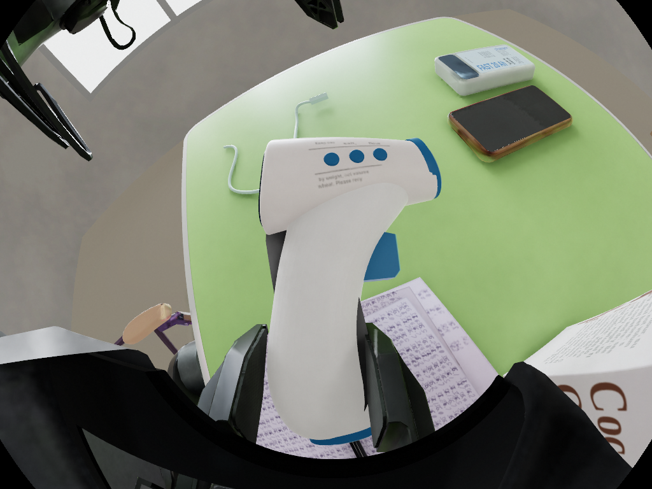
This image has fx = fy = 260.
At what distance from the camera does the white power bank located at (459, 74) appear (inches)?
9.5

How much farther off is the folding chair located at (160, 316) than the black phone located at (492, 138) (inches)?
5.6

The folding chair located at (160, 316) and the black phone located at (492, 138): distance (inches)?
20.1

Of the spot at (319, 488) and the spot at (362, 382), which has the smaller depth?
spot at (319, 488)

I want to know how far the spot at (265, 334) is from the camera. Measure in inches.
4.2

